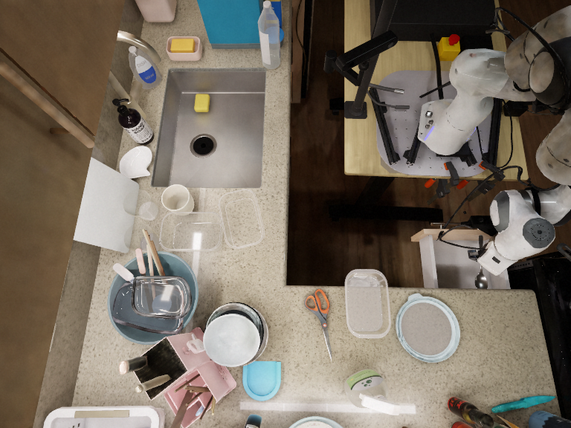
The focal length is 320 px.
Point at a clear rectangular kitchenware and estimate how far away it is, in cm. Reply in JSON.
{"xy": [173, 296], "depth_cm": 93.2}
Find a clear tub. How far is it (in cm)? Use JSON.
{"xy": [246, 209], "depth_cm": 112.0}
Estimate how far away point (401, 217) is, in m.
1.909
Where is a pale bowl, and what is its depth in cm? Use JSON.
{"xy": [238, 344], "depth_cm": 94.2}
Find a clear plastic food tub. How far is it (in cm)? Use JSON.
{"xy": [358, 283], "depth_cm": 103.4}
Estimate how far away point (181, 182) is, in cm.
132.3
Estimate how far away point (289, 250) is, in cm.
194.6
